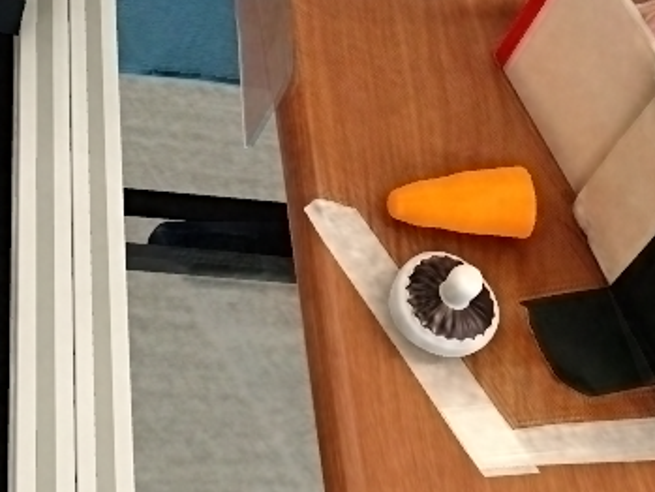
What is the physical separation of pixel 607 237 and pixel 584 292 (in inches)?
1.05

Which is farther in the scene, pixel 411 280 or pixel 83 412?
pixel 411 280

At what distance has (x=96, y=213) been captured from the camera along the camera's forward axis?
508 millimetres

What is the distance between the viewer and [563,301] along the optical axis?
594mm

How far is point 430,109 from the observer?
2.077 ft

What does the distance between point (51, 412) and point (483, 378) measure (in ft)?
0.607

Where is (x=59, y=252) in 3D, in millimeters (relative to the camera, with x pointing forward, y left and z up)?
(493, 96, -2)

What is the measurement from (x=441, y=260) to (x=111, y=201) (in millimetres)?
138

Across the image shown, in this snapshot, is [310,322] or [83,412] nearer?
[83,412]

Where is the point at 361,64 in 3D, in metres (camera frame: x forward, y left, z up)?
(0.634, -0.016, 0.084)

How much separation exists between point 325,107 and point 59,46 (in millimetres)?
126

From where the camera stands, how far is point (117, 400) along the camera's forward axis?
1.534ft

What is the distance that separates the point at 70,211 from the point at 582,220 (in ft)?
0.785

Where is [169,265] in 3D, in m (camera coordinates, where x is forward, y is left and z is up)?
(1.311, 0.151, -0.019)

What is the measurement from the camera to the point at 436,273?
552 mm

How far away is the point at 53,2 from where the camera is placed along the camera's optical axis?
0.558 meters

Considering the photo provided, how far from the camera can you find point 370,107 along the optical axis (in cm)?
62.1

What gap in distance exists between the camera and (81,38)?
55.2cm

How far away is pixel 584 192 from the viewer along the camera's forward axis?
0.615 metres

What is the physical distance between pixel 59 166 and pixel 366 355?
5.55 inches
